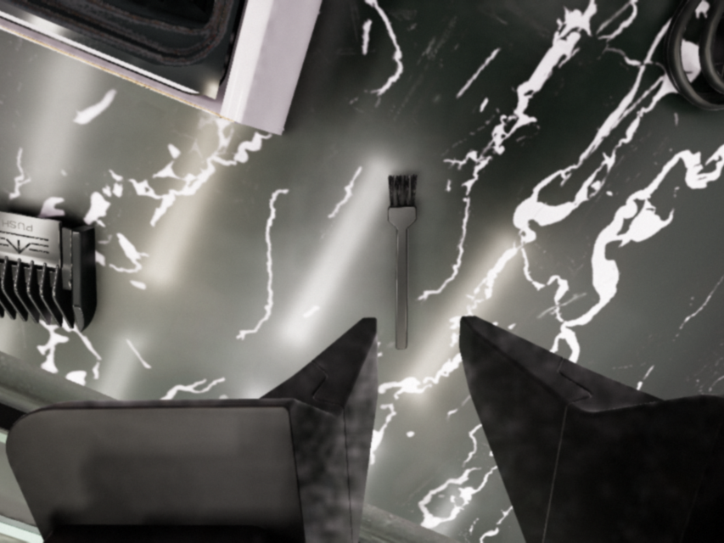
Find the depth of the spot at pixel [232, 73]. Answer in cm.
It's about 8.8 cm away.
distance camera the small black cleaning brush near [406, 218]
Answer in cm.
Around 15.8 cm.
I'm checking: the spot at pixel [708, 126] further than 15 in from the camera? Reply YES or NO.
NO
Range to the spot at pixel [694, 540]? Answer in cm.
Estimated at 3.7 cm.
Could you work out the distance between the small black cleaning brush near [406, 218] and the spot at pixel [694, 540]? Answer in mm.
They're about 132 mm apart.
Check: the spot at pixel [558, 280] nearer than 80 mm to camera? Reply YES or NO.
NO
